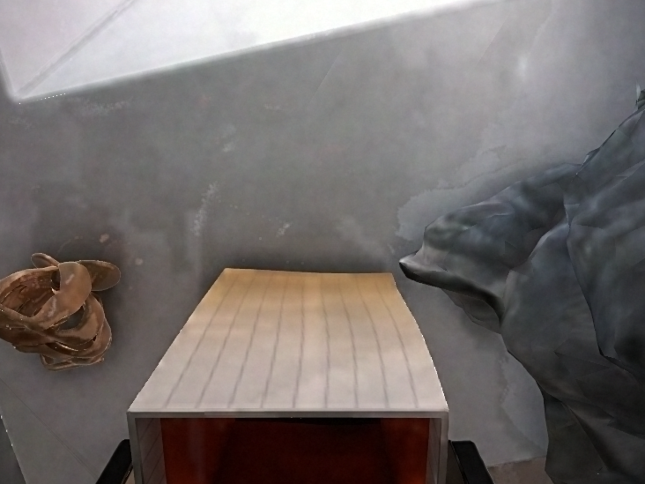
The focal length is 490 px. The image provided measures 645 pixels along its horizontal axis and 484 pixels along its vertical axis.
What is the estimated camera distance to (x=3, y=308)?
0.499 feet

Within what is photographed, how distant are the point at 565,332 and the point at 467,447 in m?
0.047

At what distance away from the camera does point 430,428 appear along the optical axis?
0.397ft

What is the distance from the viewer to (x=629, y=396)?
0.136 metres

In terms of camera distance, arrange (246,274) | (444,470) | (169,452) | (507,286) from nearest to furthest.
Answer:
(444,470)
(169,452)
(507,286)
(246,274)

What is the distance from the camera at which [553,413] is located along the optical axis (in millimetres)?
184

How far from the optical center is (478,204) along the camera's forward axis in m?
0.166

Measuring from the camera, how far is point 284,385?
0.115 m

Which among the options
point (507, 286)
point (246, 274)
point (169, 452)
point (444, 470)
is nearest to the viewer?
point (444, 470)

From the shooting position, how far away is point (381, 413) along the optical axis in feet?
0.351

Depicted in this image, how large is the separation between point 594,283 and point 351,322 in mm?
65

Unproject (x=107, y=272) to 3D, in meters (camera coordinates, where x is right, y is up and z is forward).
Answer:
(-0.083, -0.012, 0.189)

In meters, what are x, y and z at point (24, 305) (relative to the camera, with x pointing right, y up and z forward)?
(-0.111, -0.024, 0.181)

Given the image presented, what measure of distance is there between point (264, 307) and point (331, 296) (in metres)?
0.024

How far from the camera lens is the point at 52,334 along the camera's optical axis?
164mm

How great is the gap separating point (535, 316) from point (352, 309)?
56mm

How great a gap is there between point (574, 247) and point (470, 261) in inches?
1.68

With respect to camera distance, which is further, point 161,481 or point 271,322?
point 271,322

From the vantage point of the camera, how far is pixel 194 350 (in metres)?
0.132

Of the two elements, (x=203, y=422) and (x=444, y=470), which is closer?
(x=444, y=470)

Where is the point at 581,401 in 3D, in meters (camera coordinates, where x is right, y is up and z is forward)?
(0.079, -0.049, 0.150)

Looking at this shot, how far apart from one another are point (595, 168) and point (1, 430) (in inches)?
23.77

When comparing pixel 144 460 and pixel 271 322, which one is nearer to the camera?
pixel 144 460
